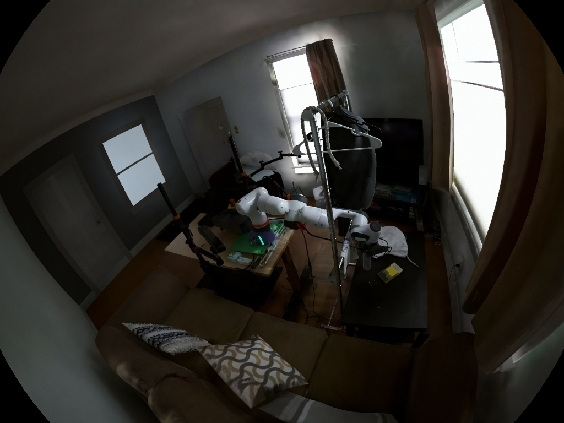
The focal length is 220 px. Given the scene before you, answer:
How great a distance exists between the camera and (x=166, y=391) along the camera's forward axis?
64.7 centimetres

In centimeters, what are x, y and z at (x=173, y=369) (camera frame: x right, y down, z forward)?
(-55.9, 81.8, 80.7)

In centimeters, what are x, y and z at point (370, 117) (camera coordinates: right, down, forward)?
(112.8, -120.6, 242.2)

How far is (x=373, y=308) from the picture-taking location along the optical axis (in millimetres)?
1210

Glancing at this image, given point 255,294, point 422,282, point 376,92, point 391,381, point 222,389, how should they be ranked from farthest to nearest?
point 376,92 → point 255,294 → point 422,282 → point 222,389 → point 391,381

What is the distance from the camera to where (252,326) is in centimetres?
132.5

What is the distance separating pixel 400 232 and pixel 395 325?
846 millimetres

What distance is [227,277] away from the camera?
6.892ft

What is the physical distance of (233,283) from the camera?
2006mm

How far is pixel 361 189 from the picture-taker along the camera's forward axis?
1.308m

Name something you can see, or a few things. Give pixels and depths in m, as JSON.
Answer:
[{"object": "fringed striped pillow", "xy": [164, 340], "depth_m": 0.970}, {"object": "white clothes hanger", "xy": [378, 143], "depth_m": 0.813}, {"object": "wavy patterned pillow", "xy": [249, 380], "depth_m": 0.796}, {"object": "clothes rack", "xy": [305, 113], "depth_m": 0.622}]

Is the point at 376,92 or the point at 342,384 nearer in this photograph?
the point at 342,384

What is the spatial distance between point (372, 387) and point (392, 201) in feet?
6.860

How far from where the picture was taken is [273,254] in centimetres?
149.3

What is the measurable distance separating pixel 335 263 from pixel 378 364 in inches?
25.66

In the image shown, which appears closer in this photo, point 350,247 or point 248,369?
point 248,369

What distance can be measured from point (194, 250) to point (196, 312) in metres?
0.858

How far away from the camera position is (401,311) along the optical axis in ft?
3.670
